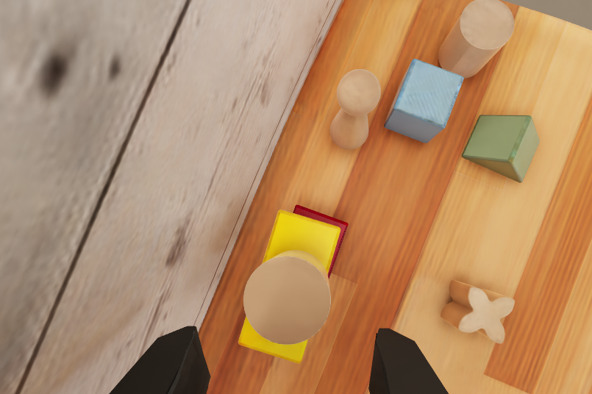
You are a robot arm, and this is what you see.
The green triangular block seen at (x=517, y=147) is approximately 4 cm in width.
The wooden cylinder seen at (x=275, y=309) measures 3 cm across.
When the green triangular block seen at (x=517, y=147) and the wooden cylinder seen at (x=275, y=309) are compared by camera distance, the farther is the green triangular block.
